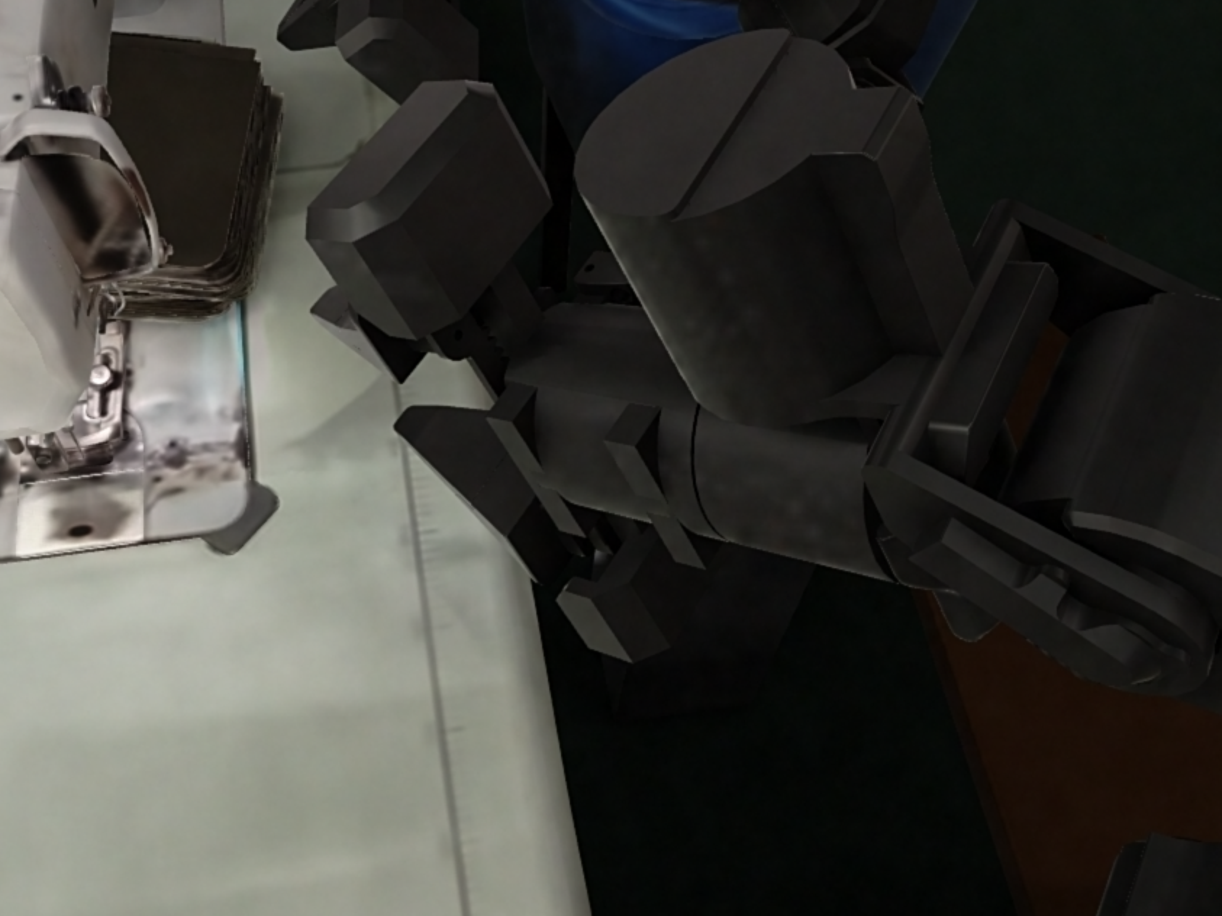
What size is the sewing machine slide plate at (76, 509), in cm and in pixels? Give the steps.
Physical size ≈ 6.2 cm
Edge pixels: (17, 521), (143, 505)
Apparent size = sqrt((143 - 17)^2 + (521 - 505)^2) = 127 px
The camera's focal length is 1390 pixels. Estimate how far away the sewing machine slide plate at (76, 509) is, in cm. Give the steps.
Depth = focal length * physical size / apparent size = 1390 * 6.2 / 127 = 67.9 cm
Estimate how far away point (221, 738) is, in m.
0.630
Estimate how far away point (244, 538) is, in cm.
68.3
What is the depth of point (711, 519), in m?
0.337
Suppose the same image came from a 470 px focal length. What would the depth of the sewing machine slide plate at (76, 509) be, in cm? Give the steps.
Depth = focal length * physical size / apparent size = 470 * 6.2 / 127 = 22.9 cm
